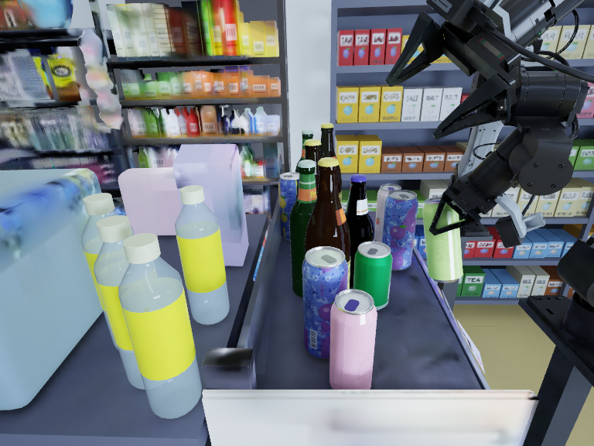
From the viewpoint of this photo, the tall light green can at (x=445, y=263) is 23.5 in away.
Between the water bottle at (x=203, y=249) and the tall purple can at (x=397, y=218), the one that lies farther from the camera is the tall purple can.
Of pixel (x=482, y=44) and the pink can at (x=344, y=372), the one sitting further away is the pink can at (x=344, y=372).
